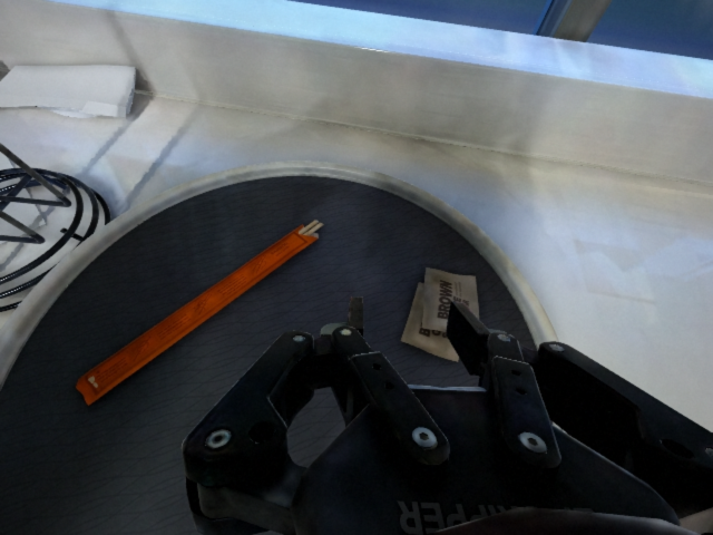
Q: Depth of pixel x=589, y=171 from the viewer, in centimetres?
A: Around 40.1 cm.
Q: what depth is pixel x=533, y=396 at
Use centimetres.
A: It's 8.3 cm away.
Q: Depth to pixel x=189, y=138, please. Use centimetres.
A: Around 39.6 cm.
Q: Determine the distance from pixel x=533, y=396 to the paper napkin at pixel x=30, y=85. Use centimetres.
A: I get 68.8 cm.
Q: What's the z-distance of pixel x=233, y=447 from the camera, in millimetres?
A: Estimated at 67 mm.
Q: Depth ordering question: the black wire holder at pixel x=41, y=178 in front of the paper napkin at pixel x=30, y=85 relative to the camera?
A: yes
